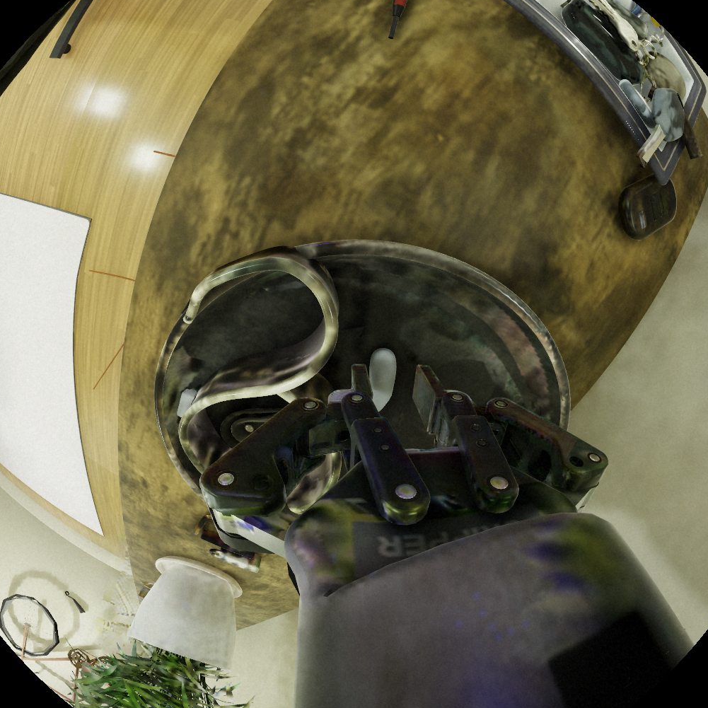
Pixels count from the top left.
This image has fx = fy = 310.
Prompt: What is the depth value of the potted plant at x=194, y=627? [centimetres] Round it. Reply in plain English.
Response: Roughly 27 cm from the viewpoint.

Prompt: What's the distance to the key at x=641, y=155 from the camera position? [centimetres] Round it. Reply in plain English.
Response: Somewhere near 9 cm.

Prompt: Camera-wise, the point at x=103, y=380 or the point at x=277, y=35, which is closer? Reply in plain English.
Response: It's the point at x=277, y=35.

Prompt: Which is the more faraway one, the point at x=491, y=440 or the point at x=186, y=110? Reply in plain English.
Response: the point at x=186, y=110

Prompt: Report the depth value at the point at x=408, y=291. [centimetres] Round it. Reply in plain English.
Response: 15 cm or so.

